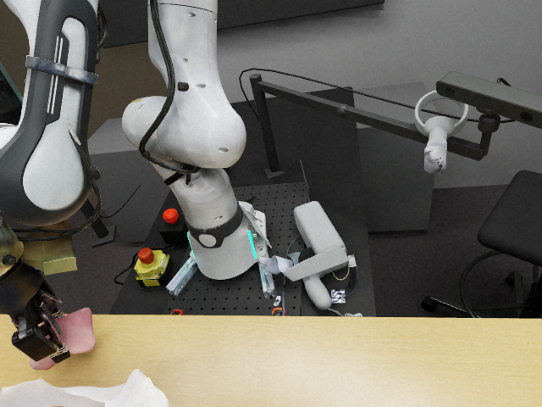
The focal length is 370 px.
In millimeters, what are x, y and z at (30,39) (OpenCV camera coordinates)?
(-250, -171, 390)

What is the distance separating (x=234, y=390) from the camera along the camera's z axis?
1.749 feet

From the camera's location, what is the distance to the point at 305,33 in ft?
5.972

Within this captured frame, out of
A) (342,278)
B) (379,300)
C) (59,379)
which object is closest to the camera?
(59,379)

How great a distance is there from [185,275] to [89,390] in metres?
0.423

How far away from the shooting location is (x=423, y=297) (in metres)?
1.738

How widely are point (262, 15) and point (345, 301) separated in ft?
4.774

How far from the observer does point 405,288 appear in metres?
1.791

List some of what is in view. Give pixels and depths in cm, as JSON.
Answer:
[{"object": "stool", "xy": [500, 230], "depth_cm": 104.6}, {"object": "grey rounded cylinder", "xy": [322, 296], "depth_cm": 74.9}, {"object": "emergency stop", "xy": [158, 272], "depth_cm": 89.1}, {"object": "light grey box", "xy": [311, 227], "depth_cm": 83.9}]

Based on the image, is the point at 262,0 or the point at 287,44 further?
the point at 287,44

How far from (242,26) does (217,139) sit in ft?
4.828

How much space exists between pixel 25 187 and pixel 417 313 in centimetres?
166.7

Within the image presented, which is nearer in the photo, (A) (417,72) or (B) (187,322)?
(B) (187,322)

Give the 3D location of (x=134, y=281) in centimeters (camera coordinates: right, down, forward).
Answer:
(-34.2, 19.4, 93.6)

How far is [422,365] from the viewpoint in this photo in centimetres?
51.5

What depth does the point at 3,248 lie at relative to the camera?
0.452 metres

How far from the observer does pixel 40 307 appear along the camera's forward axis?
51.9cm

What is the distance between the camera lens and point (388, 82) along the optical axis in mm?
1924
